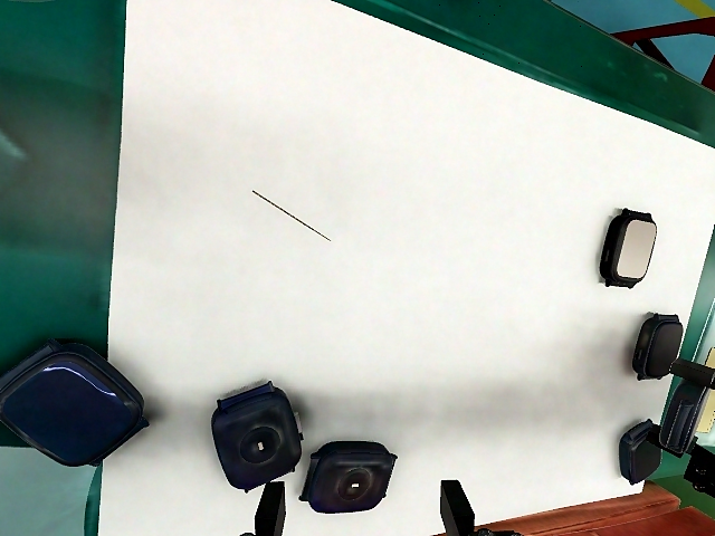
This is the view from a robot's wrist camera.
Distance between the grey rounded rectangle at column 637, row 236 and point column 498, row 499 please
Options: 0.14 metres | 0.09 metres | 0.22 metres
0.22 metres
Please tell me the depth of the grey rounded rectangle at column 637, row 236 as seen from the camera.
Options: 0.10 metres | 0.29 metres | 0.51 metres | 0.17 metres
0.29 metres
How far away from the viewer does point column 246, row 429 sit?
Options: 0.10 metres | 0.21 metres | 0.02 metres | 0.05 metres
0.21 metres
